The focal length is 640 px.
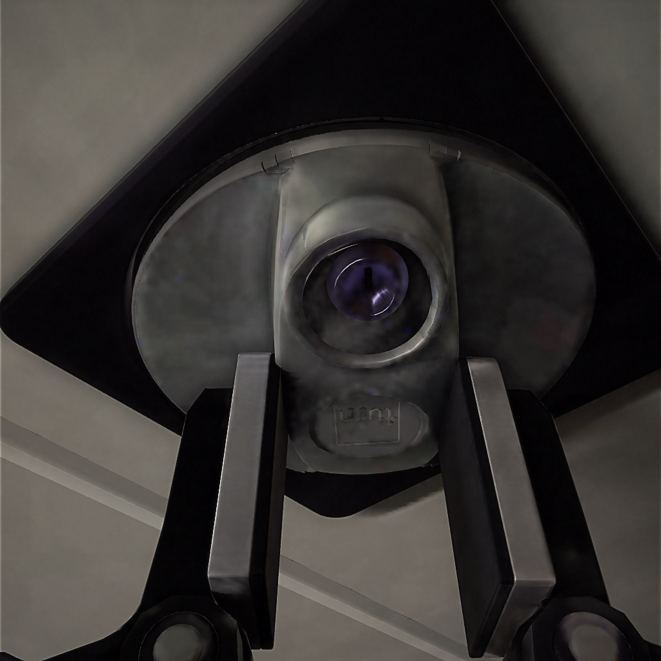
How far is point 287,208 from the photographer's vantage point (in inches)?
3.23

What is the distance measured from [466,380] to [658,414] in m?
0.06

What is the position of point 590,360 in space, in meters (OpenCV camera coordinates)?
(0.045, 0.005, 0.111)

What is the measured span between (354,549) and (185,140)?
11.9 centimetres

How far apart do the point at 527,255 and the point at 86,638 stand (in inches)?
8.10

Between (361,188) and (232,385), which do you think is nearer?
(361,188)

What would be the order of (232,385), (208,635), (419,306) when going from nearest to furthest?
(208,635)
(419,306)
(232,385)

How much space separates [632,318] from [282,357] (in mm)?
58

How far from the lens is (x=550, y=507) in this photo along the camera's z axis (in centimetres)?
8.1

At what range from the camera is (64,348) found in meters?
0.11

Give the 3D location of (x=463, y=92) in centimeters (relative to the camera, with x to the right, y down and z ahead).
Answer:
(1.6, -2.9, 7.8)

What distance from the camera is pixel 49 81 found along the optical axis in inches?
3.14

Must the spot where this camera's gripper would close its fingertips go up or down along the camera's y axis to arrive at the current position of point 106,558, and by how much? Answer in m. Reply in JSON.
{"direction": "down", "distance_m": 0.055}

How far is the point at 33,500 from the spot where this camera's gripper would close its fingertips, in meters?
0.10

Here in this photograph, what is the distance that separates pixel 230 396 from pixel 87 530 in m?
0.10

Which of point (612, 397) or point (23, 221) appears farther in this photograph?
point (612, 397)

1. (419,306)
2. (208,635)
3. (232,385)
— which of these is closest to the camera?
(208,635)

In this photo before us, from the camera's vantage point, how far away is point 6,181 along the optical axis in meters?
0.09

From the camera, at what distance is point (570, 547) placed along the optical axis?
0.08 meters

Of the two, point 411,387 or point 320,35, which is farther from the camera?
point 411,387

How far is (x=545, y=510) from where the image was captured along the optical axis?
0.08m

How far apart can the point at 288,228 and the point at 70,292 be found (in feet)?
0.13

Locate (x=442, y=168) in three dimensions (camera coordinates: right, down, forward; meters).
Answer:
(0.014, -0.021, 0.082)

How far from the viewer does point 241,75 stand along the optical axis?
76 mm

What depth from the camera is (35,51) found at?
7.7 cm

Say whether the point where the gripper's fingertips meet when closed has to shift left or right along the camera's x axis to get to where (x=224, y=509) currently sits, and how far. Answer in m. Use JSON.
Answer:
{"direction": "left", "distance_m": 0.018}

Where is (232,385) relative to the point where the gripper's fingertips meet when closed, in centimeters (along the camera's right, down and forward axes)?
(-2.4, 0.0, 1.4)
